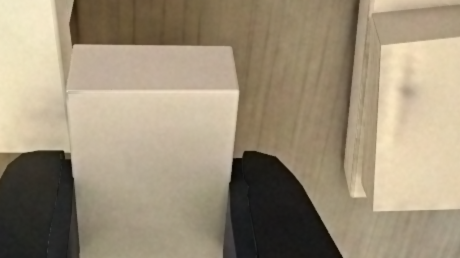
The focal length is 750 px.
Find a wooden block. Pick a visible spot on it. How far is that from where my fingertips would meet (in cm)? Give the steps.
Where the fingertips would meet: pixel (151, 185), depth ~ 15.6 cm
Wooden block: pixel (145, 229), depth ~ 15.1 cm
Forward = object depth - fingertip depth = 15.1 - 15.6 = -0.5 cm
Right of the fingertips ~ -0.1 cm
Down from the fingertips ~ 0.8 cm
Total distance = sqrt(forward**2 + right**2 + down**2) = sqrt((-0.5)**2 + (-0.1)**2 + 0.8**2) = 0.9 cm
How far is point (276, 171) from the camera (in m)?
0.15
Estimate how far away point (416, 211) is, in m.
0.26
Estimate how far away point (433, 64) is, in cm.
18.7
